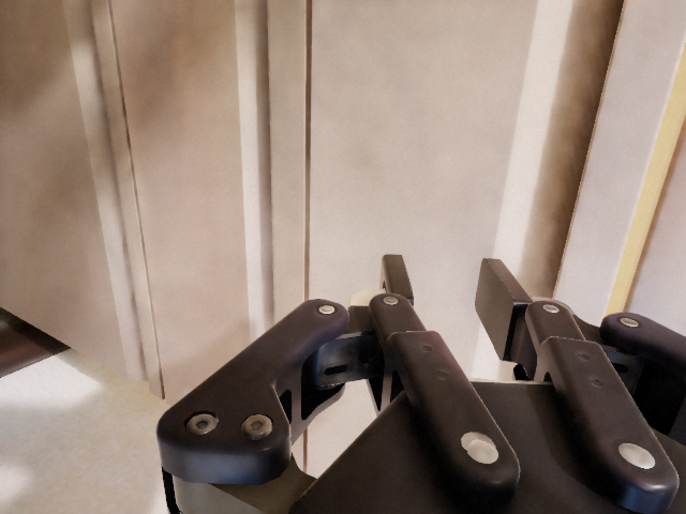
What's the as-the-crow-flies distance from point 297,190 to point 419,147 (mm)? Return JSON. Answer: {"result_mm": 72}
Could you tell me how far apart point 361,501 and point 147,144 really are (mm)? Return JSON. Answer: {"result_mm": 274}
What is the distance between the camera and point 147,144 (mm)? Return JSON. Answer: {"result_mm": 284}
Which has the larger depth value, point 297,190 or point 513,477? Return JSON. Answer: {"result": "point 297,190"}
Give me the range from the camera to point 361,501. Measure in mm. Return JSON. Answer: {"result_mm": 68}
